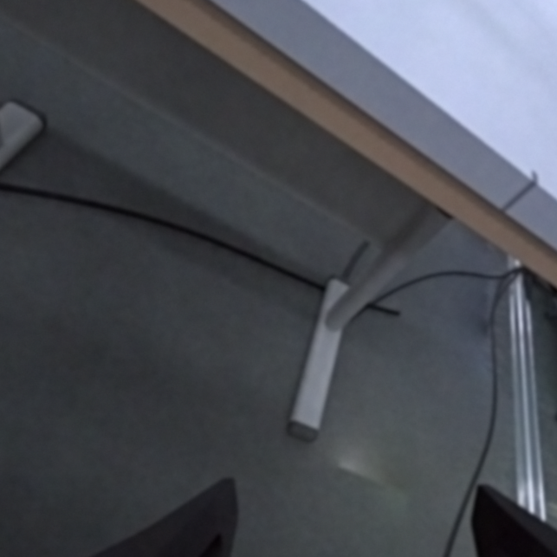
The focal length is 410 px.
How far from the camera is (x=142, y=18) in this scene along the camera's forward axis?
0.66 meters

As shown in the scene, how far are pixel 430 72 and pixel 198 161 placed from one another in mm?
993

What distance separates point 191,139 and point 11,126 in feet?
1.20

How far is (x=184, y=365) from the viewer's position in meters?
0.79

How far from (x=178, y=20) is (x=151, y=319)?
70.2cm

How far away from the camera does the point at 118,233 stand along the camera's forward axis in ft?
3.01

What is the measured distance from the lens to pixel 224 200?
3.553 ft

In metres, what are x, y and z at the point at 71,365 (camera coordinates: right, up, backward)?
(-0.334, -0.161, -0.728)

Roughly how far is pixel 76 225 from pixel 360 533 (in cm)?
80.7

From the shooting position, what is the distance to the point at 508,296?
1346 millimetres

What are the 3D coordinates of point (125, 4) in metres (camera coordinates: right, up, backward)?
(-0.177, 0.317, -0.654)

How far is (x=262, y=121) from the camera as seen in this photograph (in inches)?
27.34

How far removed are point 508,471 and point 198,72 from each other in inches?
42.11

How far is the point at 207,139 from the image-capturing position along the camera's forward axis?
2.449 ft

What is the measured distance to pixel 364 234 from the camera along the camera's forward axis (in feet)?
2.53

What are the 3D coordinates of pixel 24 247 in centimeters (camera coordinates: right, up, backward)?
(-42.8, 2.8, -83.0)

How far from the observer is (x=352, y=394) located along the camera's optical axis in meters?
0.89

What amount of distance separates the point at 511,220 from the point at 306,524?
696 mm
